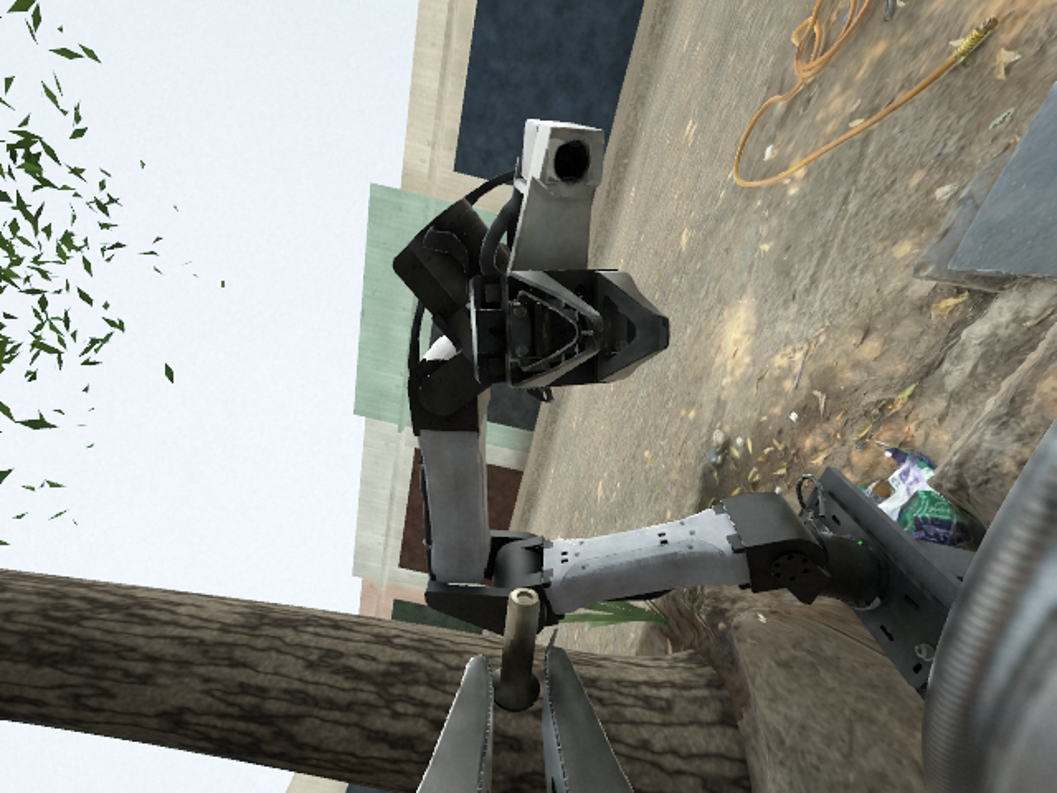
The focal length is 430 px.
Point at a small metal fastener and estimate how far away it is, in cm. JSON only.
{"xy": [517, 679], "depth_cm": 8.1}
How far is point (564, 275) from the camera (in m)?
0.240
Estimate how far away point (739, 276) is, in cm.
168.7
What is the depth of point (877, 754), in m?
0.511
